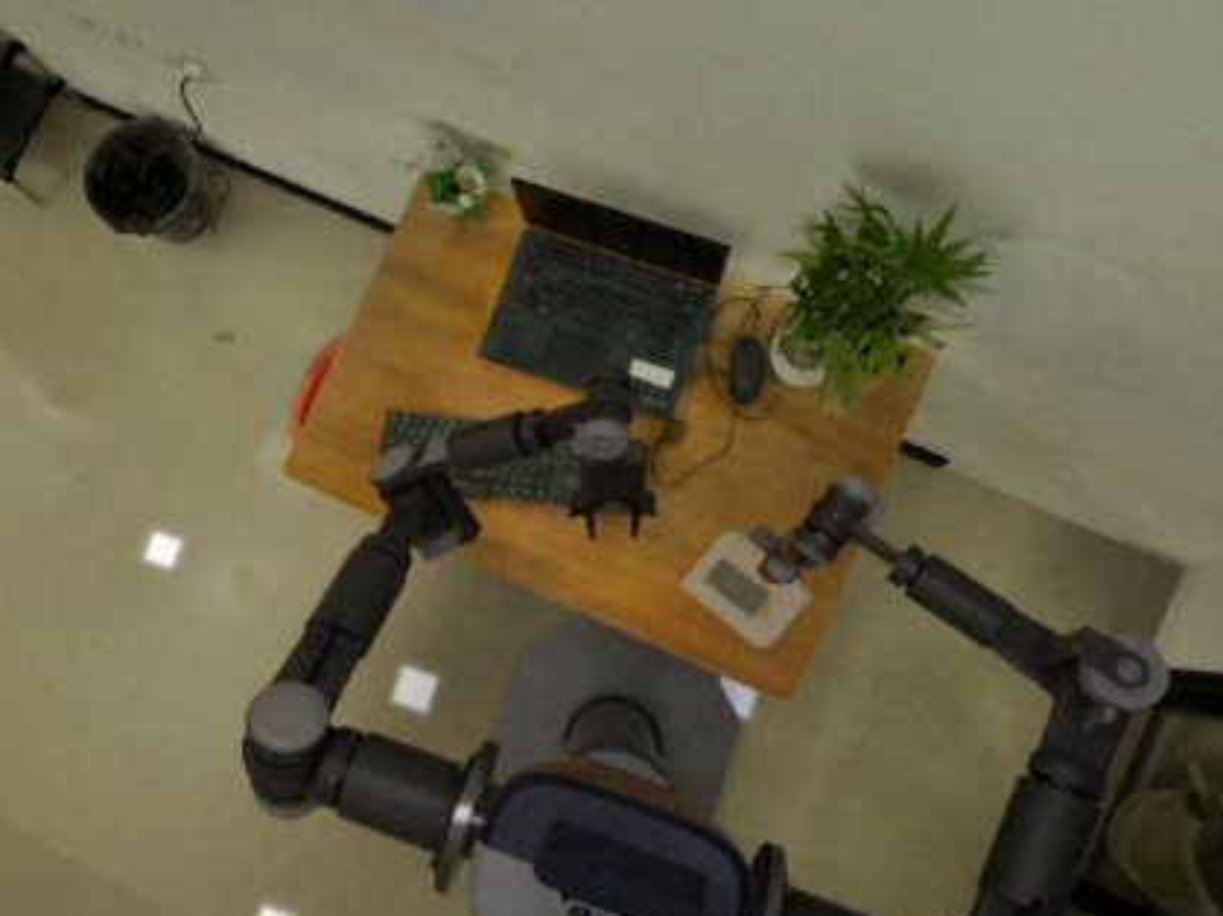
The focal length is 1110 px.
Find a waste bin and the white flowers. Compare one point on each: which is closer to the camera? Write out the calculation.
Waste bin: pixel (126, 193), depth ≈ 244.4 cm
White flowers: pixel (450, 173), depth ≈ 180.2 cm
Depths: 180.2 < 244.4
Closer: white flowers
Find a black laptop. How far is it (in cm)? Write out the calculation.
Position in the image: (544, 293)
Opposite edges: (508, 271), (700, 335)
Apparent size = √((700 − 508)² + (335 − 271)²) = 202 px
Real size ≈ 33.2 cm
Distance = focal length × real size / apparent size = 1110 × 33.2 / 202 = 182.4 cm
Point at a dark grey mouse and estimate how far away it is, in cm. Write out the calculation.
Position in the image: (748, 371)
Opposite edges: (745, 336), (745, 405)
Apparent size = 405 − 336 = 69 px
Real size ≈ 11.2 cm
Distance = focal length × real size / apparent size = 1110 × 11.2 / 69 = 180.2 cm
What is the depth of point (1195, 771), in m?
1.976
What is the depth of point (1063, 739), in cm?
115.4
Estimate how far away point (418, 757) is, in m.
1.244
